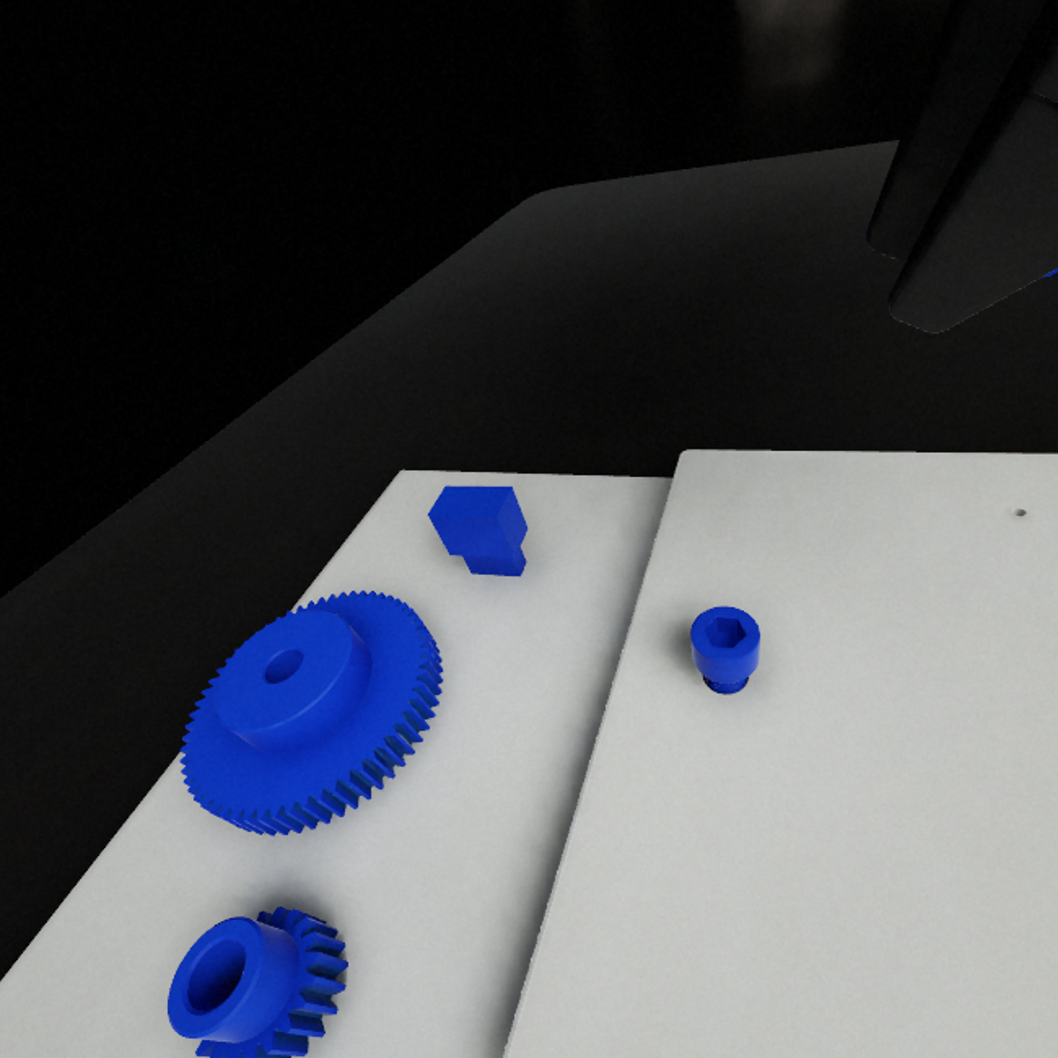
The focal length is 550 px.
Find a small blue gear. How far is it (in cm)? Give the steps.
Pixel: (267, 979)
Edge pixels: (179, 963), (333, 1015)
Size in pixels = √((333 − 179)² + (1015 − 963)²) = 163 px
True size ≈ 2.7 cm
Depth = focal length × true size / size in pixels = 550 × 2.7 / 163 = 9.1 cm
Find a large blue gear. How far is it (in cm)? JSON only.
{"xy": [332, 715], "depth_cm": 12.6}
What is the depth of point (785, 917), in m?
0.08
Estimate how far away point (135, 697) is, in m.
0.17
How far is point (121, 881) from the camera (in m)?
0.12
